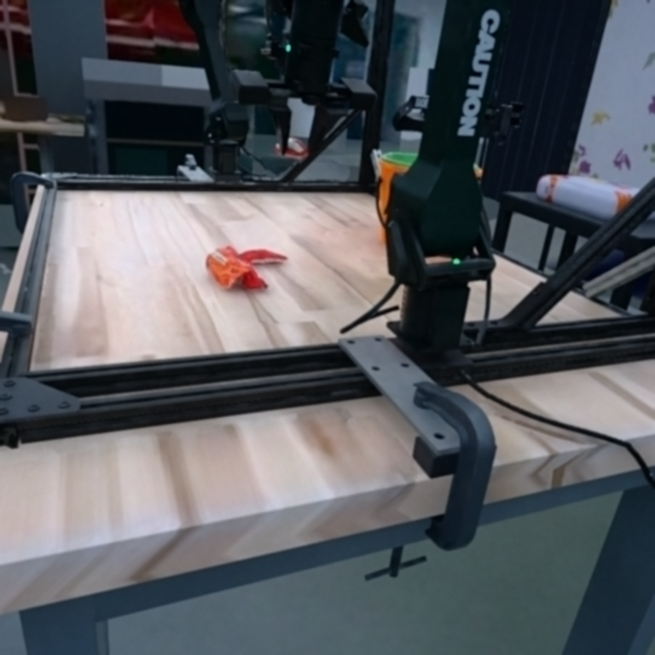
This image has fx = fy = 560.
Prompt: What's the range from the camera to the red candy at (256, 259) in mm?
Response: 812

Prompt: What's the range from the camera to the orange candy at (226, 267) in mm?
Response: 718

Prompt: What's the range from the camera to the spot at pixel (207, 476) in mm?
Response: 388

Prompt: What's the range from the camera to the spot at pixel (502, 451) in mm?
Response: 446

